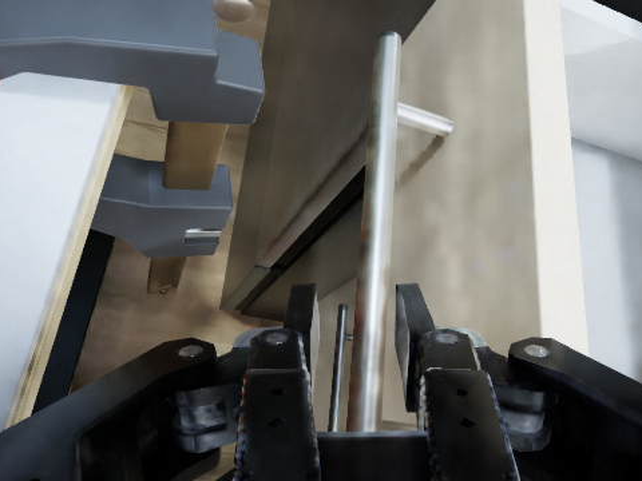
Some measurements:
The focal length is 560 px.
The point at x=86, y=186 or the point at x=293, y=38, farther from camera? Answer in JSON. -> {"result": "point at x=293, y=38"}
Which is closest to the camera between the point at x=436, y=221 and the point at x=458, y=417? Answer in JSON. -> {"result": "point at x=458, y=417"}
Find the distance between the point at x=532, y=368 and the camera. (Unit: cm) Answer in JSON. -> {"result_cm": 11.2}
